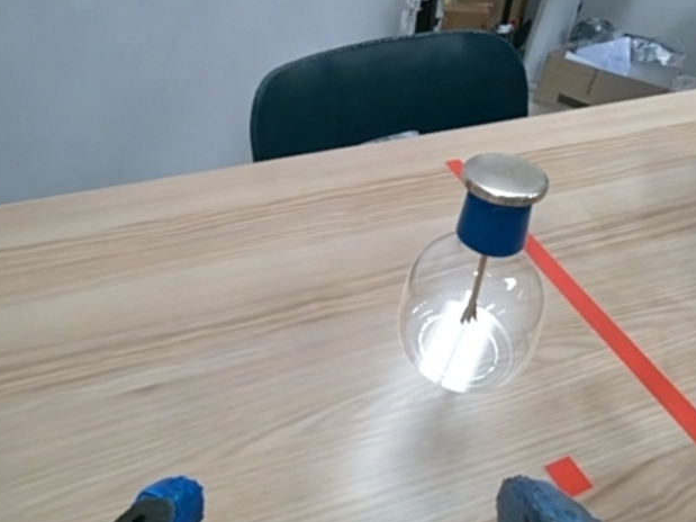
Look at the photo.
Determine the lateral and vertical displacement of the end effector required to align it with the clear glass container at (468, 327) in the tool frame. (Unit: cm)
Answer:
Right: 8.1 cm, then down: 8.4 cm.
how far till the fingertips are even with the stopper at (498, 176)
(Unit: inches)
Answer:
Approx. 7.0 in.
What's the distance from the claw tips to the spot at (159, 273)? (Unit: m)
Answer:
Approx. 0.350 m.
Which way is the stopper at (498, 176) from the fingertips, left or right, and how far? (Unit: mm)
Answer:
Right: 92 mm.
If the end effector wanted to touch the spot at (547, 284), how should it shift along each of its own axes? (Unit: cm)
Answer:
Right: 18.6 cm, then down: 12.6 cm, then forward: 28.0 cm.
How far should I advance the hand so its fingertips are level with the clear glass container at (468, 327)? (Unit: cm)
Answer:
Approx. 16.3 cm.
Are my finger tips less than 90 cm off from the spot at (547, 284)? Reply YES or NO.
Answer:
YES.
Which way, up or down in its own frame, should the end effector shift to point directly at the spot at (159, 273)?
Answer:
Down.
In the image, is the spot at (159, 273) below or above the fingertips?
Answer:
Above.
